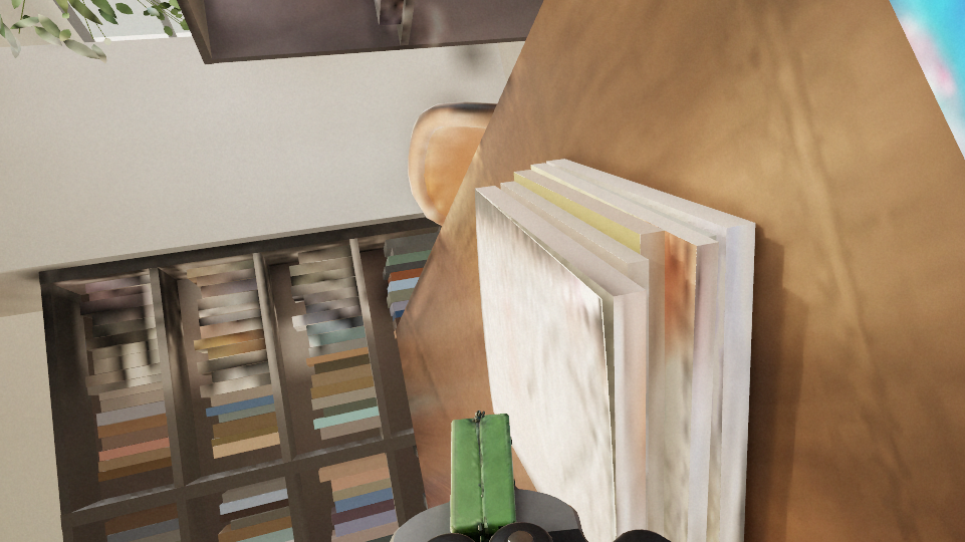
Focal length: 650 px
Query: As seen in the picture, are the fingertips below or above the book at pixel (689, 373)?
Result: Below
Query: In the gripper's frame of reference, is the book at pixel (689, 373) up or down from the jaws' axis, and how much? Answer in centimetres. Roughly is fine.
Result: 7 centimetres down
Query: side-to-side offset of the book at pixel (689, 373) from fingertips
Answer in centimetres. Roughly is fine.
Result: 11 centimetres right
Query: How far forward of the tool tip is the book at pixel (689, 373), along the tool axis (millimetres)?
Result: 143 millimetres
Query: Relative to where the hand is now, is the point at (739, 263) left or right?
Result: Right
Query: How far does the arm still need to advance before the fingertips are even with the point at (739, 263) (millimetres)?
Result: 154 millimetres
